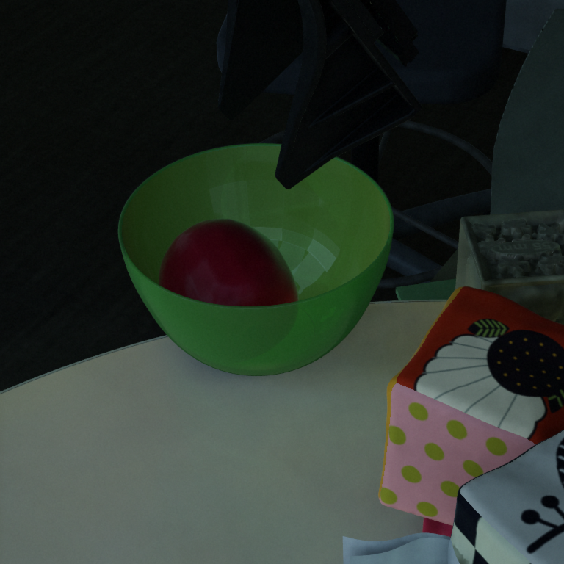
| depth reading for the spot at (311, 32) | 59.2 centimetres |
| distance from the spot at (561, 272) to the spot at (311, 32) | 17.0 centimetres |
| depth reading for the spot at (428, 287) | 173.9 centimetres |
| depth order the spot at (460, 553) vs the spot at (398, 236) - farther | The spot at (398, 236) |
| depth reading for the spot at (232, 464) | 67.8 centimetres |
